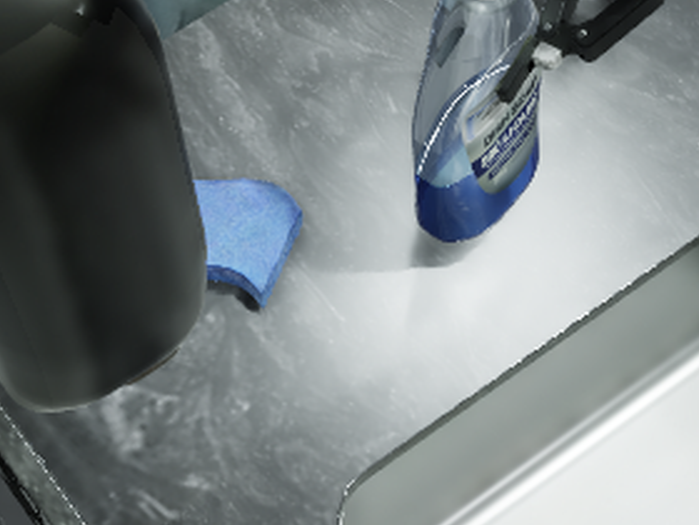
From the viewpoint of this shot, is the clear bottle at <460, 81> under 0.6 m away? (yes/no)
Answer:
no
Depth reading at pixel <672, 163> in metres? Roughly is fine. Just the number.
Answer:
1.3
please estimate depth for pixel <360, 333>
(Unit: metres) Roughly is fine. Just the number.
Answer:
1.2
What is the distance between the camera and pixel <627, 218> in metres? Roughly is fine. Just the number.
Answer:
1.2
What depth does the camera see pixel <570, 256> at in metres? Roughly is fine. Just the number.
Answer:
1.2
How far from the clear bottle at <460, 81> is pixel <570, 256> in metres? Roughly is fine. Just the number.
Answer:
0.2
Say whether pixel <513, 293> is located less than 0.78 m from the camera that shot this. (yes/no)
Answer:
no
